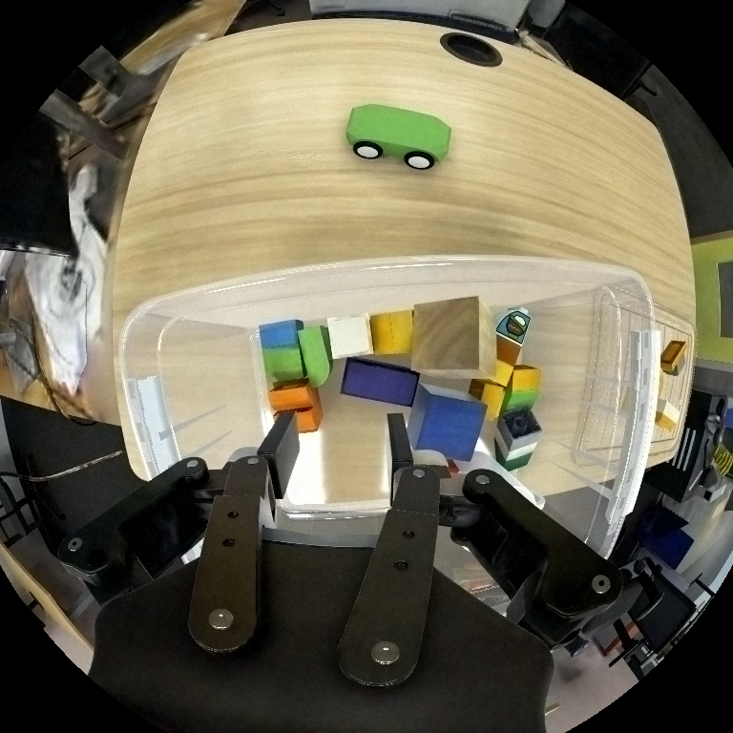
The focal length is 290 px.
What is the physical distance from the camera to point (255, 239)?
246 millimetres

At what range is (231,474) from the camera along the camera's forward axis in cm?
7.7

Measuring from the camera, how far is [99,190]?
0.30 meters

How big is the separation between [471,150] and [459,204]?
0.255ft

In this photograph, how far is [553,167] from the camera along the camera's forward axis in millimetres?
237

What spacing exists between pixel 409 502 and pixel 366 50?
0.47 m

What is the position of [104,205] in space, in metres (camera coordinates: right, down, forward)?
(-0.477, -0.293, 0.307)

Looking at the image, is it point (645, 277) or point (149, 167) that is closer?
point (149, 167)

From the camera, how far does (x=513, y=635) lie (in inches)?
1.13

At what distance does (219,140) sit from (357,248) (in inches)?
8.70

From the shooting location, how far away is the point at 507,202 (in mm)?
244

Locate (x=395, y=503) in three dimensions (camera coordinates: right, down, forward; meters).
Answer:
(0.008, 0.036, 0.069)

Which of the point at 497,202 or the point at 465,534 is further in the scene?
the point at 497,202

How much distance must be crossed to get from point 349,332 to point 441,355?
0.229ft

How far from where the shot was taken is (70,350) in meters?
0.34

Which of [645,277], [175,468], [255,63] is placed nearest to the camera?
[175,468]

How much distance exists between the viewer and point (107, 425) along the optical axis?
1.11m
